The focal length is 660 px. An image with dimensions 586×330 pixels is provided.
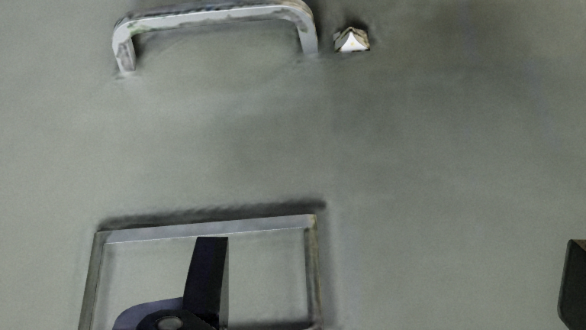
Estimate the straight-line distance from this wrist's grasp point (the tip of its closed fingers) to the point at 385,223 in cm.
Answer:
7.3

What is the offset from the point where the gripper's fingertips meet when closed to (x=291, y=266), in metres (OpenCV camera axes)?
(-0.026, 0.013, 0.065)

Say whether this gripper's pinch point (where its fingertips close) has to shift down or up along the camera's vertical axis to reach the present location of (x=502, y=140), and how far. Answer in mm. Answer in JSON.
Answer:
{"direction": "up", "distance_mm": 33}

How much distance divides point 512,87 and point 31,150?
20.9cm

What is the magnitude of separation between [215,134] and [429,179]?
0.301 feet

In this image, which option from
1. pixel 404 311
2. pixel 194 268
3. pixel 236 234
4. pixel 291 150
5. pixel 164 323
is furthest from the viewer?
pixel 291 150

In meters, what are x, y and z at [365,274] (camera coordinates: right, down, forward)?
(0.026, 0.039, 0.235)

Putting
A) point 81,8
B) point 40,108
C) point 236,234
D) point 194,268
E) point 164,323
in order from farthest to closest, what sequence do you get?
point 81,8, point 40,108, point 236,234, point 194,268, point 164,323

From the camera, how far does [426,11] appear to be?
0.317 m

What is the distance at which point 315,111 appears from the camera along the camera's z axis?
28.5 centimetres

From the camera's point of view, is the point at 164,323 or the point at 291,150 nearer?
the point at 164,323

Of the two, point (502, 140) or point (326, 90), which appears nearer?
point (502, 140)

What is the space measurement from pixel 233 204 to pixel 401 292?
2.90 inches

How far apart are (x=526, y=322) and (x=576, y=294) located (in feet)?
0.214

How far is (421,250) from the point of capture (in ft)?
0.783

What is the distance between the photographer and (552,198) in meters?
0.247

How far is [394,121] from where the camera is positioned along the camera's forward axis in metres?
0.277

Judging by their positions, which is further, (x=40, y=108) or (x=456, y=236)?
(x=40, y=108)

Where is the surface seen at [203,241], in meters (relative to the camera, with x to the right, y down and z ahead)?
(-0.021, 0.018, 0.153)

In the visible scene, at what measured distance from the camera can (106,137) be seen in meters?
0.288

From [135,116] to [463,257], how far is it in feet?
0.502

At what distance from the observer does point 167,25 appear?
29.1 cm

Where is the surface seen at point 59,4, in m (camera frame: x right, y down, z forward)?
(-0.123, -0.085, 0.349)

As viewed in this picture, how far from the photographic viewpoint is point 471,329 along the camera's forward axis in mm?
219

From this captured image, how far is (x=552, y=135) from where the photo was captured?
26.5 centimetres

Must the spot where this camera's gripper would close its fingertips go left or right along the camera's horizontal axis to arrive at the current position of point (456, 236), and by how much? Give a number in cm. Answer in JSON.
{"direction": "right", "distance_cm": 3.4}

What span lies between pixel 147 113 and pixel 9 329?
10.6 cm
